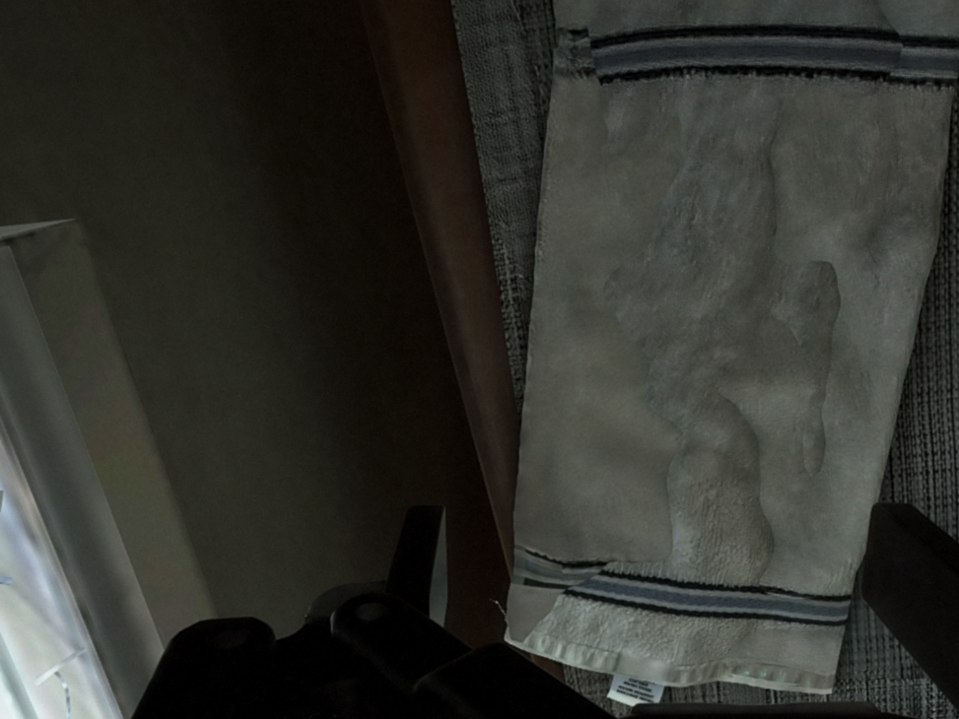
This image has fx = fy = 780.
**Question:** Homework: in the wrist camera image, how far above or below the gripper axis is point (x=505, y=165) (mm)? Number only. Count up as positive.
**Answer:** 74

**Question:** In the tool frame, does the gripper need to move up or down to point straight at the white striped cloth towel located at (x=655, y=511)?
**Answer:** down

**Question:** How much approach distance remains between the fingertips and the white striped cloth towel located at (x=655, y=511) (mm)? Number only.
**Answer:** 167

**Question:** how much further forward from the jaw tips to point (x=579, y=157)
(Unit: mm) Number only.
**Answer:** 169

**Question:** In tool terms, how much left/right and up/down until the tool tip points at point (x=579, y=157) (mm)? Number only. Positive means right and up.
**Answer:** [-1, 78]

